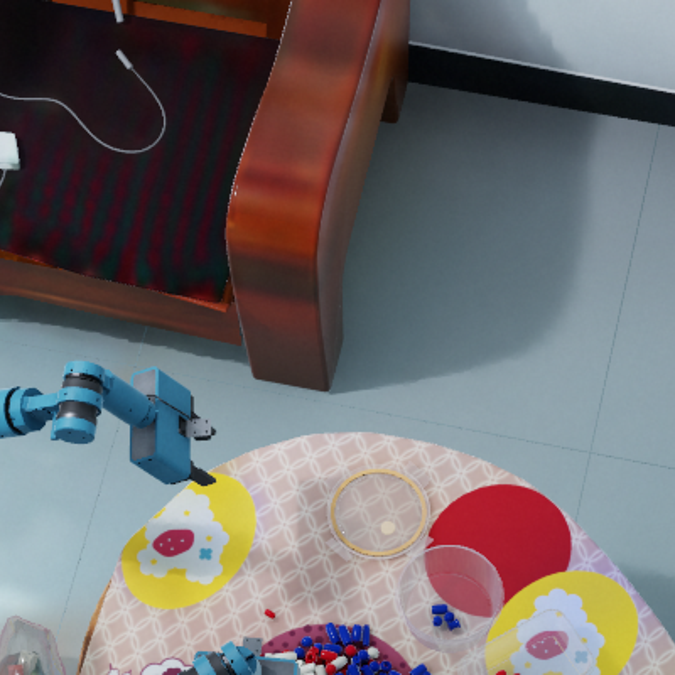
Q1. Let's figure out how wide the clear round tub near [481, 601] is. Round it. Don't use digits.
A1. Sixteen centimetres

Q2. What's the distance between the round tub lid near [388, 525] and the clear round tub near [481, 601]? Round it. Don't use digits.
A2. Eighteen centimetres

